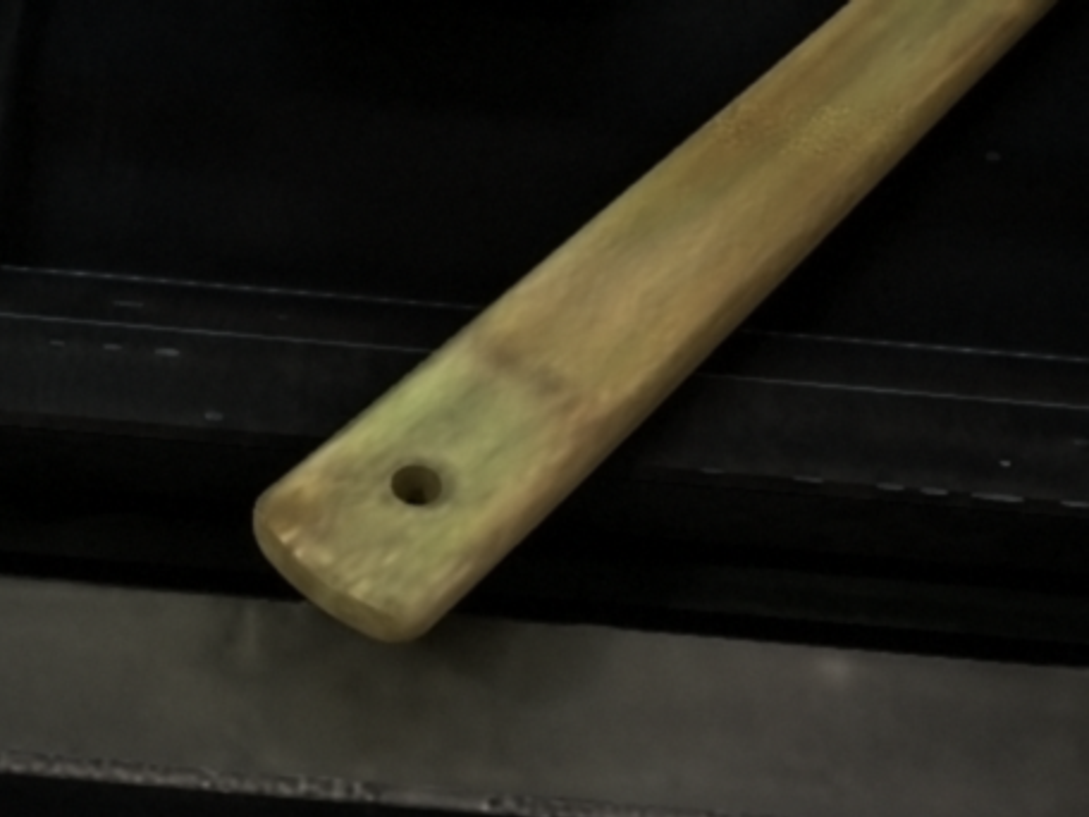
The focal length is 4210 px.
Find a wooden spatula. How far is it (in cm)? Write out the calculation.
Pixel: (645, 323)
Endpoints: (599, 214), (721, 341)
Size in pixels = √((721 − 599)² + (341 − 214)²) = 176 px
Physical size ≈ 2.4 cm
Depth = focal length × physical size ÷ size in pixels = 4210 × 2.4 ÷ 176 = 57.4 cm
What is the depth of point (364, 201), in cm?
56.3
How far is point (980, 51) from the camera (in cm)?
56.9
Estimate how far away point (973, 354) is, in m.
0.547
